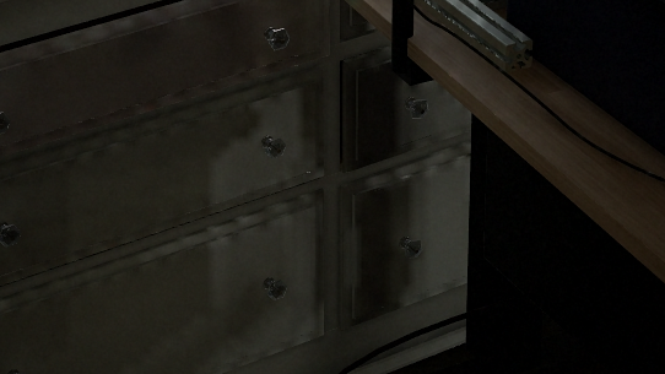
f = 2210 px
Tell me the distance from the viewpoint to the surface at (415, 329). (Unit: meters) 3.62
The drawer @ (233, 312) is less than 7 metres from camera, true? yes
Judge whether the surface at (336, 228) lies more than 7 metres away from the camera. no
